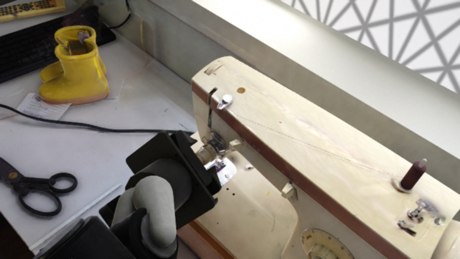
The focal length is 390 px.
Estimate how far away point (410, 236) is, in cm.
38.1
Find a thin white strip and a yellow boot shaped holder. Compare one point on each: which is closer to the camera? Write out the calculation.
Thin white strip: at (89, 207), depth ≈ 67.3 cm
Yellow boot shaped holder: at (76, 86), depth ≈ 79.7 cm
Depths: 67.3 < 79.7
Closer to the camera: thin white strip
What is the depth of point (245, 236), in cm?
58.4
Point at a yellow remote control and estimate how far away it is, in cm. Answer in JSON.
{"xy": [12, 11], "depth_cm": 100.4}
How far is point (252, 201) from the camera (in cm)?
62.5
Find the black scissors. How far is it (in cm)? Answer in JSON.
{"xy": [10, 175], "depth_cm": 68.6}
